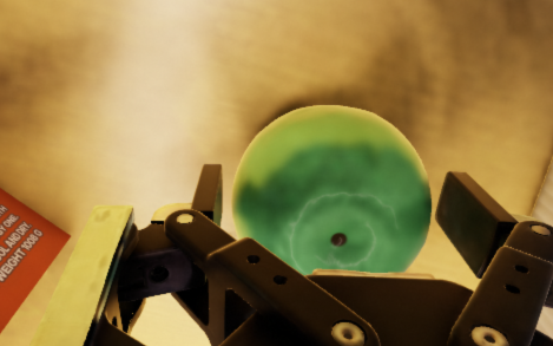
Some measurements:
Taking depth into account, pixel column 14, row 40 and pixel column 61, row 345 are 6.0 inches apart.
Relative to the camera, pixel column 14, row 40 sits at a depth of 6.7 inches.
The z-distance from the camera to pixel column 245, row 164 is 6.0 inches.
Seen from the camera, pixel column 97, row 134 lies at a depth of 7.5 inches.
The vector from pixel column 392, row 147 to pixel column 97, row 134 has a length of 5.3 inches.
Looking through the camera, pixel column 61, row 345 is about 2.7 inches away.
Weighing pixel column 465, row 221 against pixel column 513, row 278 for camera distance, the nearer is pixel column 513, row 278.
